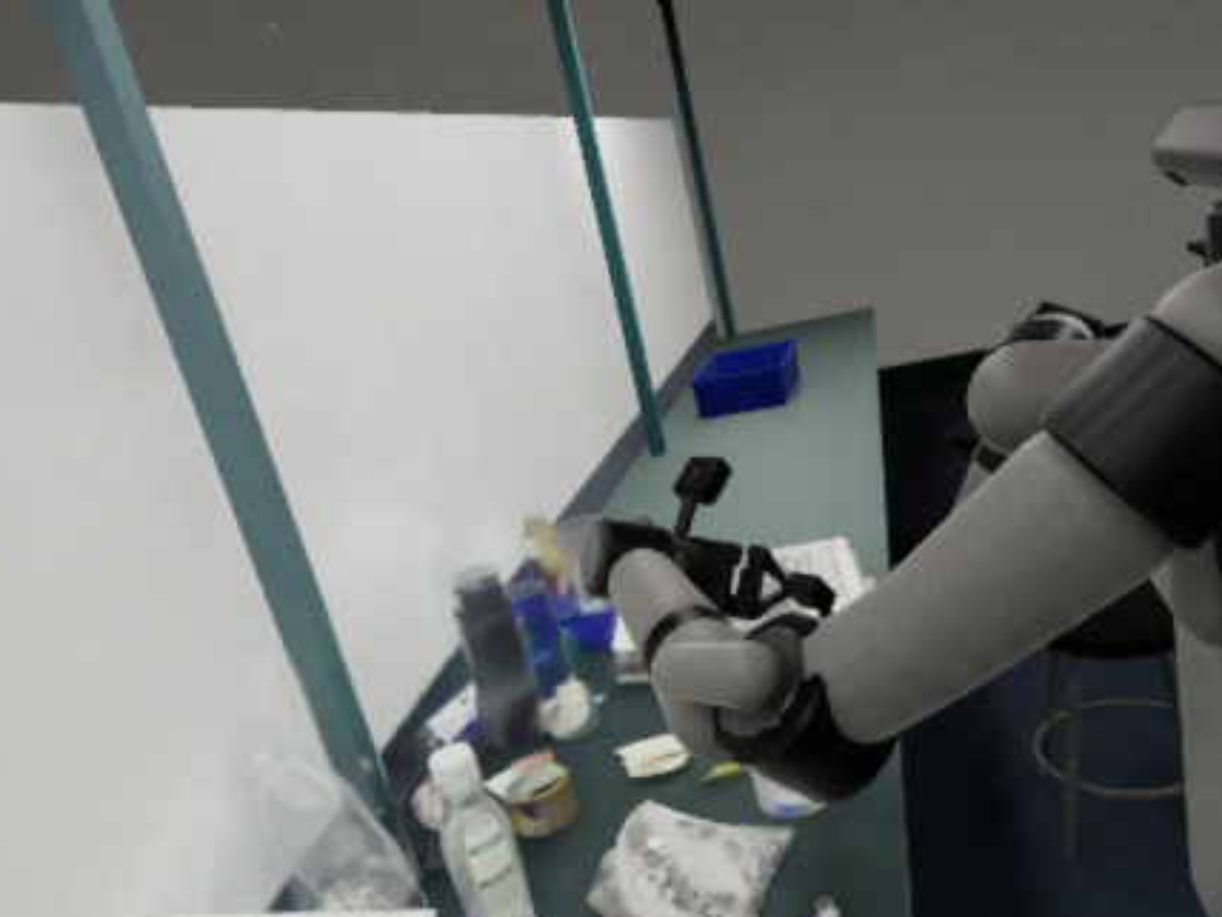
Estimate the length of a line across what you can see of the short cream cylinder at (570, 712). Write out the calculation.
Actual size ≈ 8.2 cm
Opposite edges: (562, 683), (577, 736)
Size in the image = √((577 − 562)² + (736 − 683)²) = 55 px
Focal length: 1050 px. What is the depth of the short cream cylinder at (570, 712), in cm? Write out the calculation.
Distance = focal length × actual size ÷ size in the image = 1050 × 8.2 ÷ 55 = 156.5 cm
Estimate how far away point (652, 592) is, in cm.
71.2
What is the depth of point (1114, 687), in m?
2.625
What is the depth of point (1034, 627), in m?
0.467
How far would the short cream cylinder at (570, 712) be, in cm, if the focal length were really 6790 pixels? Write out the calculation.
Distance = focal length × actual size ÷ size in the image = 6790 × 8.2 ÷ 55 = 1012.3 cm
